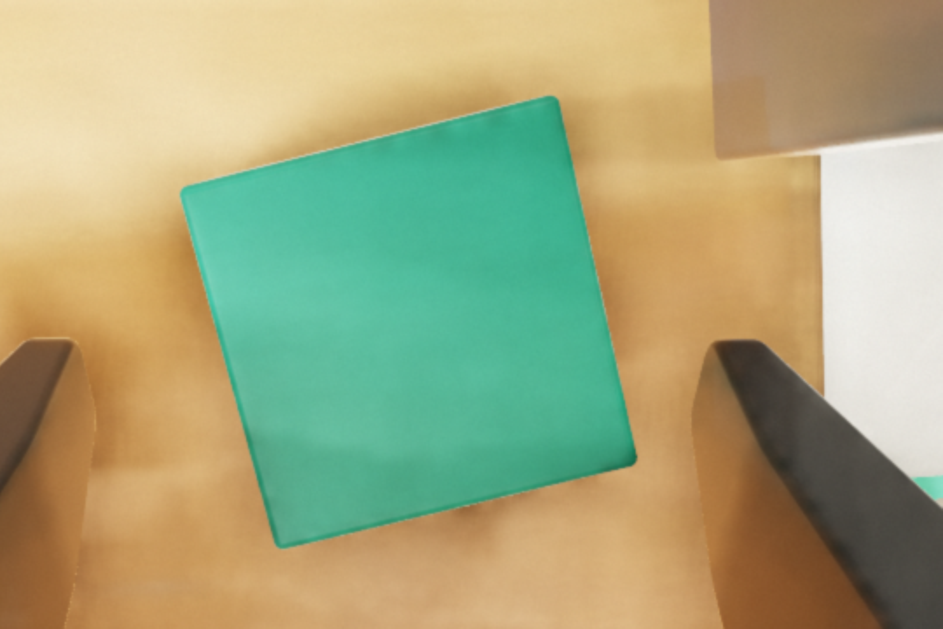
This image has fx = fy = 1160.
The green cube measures 2.9 centimetres across.
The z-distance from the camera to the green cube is 8.9 centimetres.
